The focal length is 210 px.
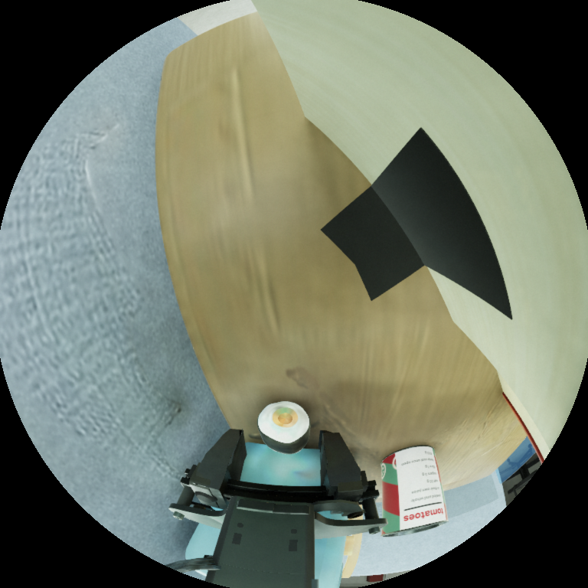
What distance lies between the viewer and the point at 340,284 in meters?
0.100

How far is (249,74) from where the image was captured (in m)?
0.069

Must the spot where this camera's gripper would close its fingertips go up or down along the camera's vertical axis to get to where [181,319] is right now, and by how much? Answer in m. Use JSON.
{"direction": "up", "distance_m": 0.075}

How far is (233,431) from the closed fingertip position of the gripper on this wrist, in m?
0.032

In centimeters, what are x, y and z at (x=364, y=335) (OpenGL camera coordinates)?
(3.8, -2.3, -10.6)

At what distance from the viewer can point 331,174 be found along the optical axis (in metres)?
0.084

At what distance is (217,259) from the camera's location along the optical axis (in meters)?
0.110

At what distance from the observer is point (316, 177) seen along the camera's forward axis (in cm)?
8.6

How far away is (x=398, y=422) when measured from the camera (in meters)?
0.123

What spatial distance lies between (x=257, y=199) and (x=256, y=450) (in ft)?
0.658

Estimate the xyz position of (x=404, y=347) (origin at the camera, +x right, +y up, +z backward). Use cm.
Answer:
(6.3, -3.0, -10.3)

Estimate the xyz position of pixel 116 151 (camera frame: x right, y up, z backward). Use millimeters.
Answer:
(-102, 82, -67)

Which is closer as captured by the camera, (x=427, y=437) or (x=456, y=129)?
(x=456, y=129)

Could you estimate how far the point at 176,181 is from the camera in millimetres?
99

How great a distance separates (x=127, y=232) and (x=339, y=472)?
166mm

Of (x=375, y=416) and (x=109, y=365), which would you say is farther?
(x=375, y=416)

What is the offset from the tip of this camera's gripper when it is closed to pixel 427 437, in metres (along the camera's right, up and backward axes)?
(0.125, -0.033, -0.014)

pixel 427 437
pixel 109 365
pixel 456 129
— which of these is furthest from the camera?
pixel 427 437

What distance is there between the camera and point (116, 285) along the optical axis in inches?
3.20

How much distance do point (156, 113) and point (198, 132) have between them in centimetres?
5.8

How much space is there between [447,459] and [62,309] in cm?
33.8

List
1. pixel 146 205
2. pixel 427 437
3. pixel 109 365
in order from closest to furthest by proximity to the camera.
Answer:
1. pixel 109 365
2. pixel 146 205
3. pixel 427 437

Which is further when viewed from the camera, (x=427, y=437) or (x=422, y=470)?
(x=427, y=437)

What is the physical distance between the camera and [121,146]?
0.226 feet

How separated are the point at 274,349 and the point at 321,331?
0.103 ft

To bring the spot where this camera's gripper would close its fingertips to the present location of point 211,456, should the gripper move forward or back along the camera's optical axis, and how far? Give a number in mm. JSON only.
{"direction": "back", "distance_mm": 33}
